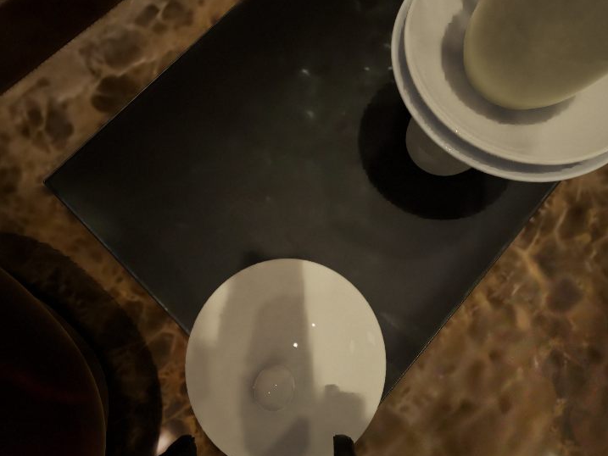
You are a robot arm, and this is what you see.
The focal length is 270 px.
[INFO] the spot at [181, 404] compared to the spot at [269, 289], nearer: spot at [269, 289]
[INFO] measured depth of the spot at [148, 120] (millimetres): 298
[INFO] the spot at [510, 436] to the spot at [405, 30] straight line (millimetres): 341
[INFO] closer to viewer the spot at [405, 30] vs the spot at [510, 436]: spot at [405, 30]
